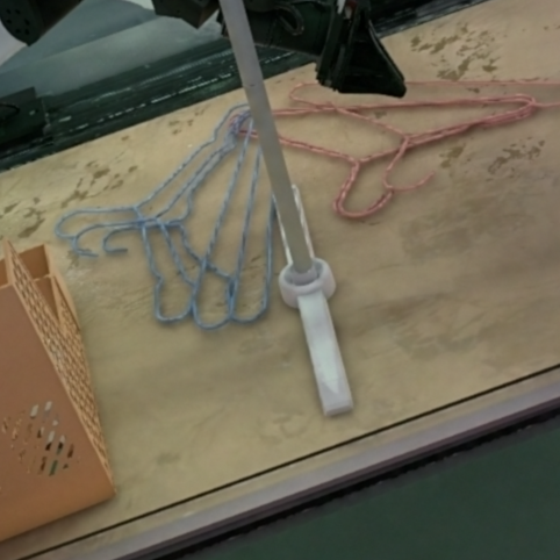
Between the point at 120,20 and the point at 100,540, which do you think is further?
the point at 120,20

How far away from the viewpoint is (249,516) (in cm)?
120.8

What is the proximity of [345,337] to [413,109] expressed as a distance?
1.344 ft

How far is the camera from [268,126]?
126.7 cm

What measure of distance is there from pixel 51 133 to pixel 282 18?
58.0cm

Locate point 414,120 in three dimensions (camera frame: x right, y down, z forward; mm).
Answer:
(168, -200, 1604)

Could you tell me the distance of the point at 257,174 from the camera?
1601 mm

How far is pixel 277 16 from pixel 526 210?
0.349 metres

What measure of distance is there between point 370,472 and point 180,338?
11.58 inches

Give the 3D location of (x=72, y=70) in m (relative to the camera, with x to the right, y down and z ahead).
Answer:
(-0.311, -0.315, 1.925)

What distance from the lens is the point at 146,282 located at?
149.1 centimetres

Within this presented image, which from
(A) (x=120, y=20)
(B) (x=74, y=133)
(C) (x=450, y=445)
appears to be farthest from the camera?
(A) (x=120, y=20)

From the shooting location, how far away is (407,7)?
181.8 centimetres

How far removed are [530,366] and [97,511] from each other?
43.9 centimetres

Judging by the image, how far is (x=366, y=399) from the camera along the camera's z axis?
4.138ft

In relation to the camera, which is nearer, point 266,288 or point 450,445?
point 450,445

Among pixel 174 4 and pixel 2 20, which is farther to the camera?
pixel 2 20

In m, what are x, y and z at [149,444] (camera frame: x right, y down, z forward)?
(-0.131, 0.164, 1.290)

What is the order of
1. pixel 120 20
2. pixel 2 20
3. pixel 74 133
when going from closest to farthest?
pixel 2 20 → pixel 74 133 → pixel 120 20

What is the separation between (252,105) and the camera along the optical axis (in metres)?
1.252

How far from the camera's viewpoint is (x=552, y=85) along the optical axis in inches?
62.42

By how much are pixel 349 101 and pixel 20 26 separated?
435 millimetres

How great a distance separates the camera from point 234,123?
1.661 metres
